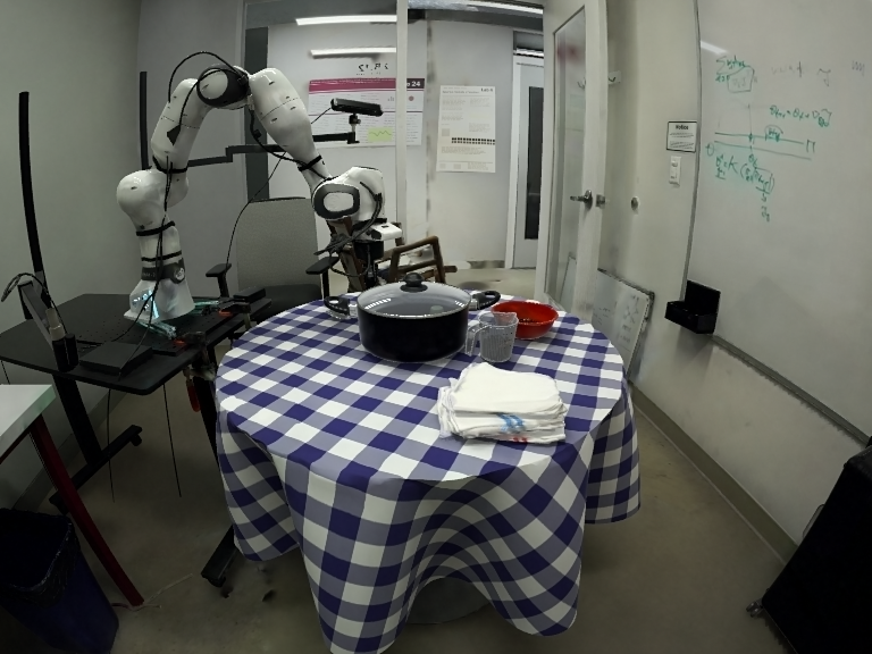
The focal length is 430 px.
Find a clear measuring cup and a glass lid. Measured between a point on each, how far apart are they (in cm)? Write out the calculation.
Clear measuring cup: at (502, 341), depth ~ 85.2 cm
Glass lid: at (420, 298), depth ~ 86.5 cm
Difference across the image ~ 18.6 cm
Depth difference = 86.5 - 85.2 = 1.3 cm
Straight-line distance = sqrt(difference across the image**2 + depth difference**2) = sqrt(18.6**2 + 1.3**2) = 18.6 cm
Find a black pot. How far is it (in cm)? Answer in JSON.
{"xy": [422, 336], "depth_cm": 83.2}
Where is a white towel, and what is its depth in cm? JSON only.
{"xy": [472, 426], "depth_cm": 61.4}
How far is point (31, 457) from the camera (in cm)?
116.0
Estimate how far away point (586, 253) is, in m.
1.976
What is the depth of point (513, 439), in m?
0.621
